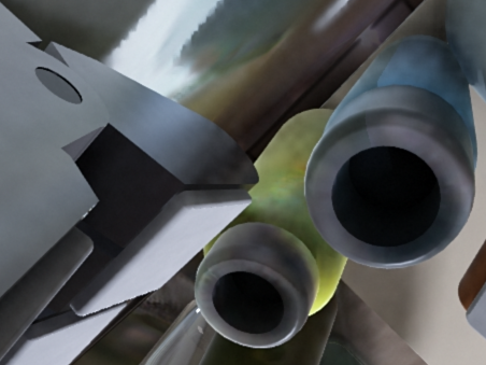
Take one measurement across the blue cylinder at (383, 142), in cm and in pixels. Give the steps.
Physical size ~ 3.4 cm
Edges: (331, 116), (475, 190)
Size in pixels = sqrt((475 - 331)**2 + (190 - 116)**2) = 162 px
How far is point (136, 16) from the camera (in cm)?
8.7
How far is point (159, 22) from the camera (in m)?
0.098
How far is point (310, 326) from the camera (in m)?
0.270
